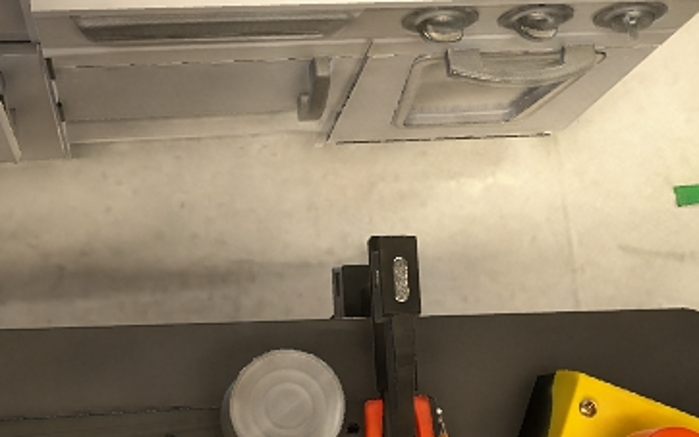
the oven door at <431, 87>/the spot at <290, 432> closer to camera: The spot at <290, 432>.
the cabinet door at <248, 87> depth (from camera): 1076 mm.
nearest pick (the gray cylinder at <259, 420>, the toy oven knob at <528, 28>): The gray cylinder.
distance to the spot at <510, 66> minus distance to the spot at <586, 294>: -232 mm.
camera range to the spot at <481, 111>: 1241 mm.
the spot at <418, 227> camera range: 1327 mm.
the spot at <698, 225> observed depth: 1374 mm.
